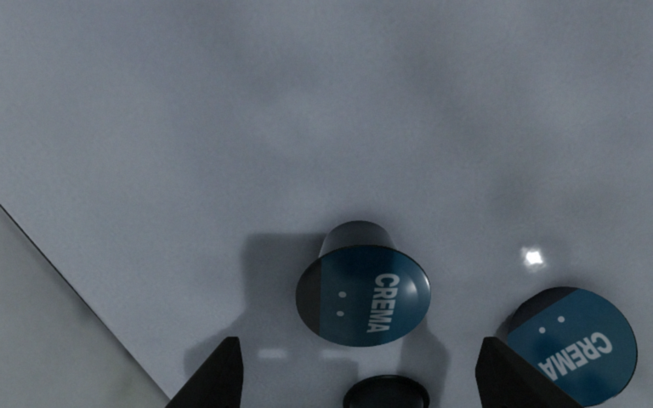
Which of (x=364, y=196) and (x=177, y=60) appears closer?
(x=177, y=60)

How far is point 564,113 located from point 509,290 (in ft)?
0.217

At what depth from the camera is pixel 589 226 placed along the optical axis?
131 millimetres

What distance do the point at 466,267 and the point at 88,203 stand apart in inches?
5.09

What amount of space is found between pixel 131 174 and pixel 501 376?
0.379 ft

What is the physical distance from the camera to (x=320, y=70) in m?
0.107

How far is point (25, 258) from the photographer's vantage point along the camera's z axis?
13.3cm

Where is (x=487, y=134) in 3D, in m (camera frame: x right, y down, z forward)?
(0.047, -0.020, 0.116)

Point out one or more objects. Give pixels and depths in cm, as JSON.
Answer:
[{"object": "blue capsule", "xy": [353, 257], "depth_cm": 10.5}]

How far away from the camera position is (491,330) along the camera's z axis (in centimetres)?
15.6

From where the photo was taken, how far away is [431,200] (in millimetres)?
127

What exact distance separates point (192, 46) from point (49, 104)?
0.151ft

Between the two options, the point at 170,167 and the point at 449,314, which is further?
the point at 449,314

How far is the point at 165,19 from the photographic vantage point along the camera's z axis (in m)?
0.101

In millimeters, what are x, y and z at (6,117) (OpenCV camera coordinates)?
(-92, -25, 114)

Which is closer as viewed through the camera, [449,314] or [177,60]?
[177,60]

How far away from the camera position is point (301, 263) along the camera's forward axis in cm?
14.0

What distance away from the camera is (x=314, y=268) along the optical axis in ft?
0.353
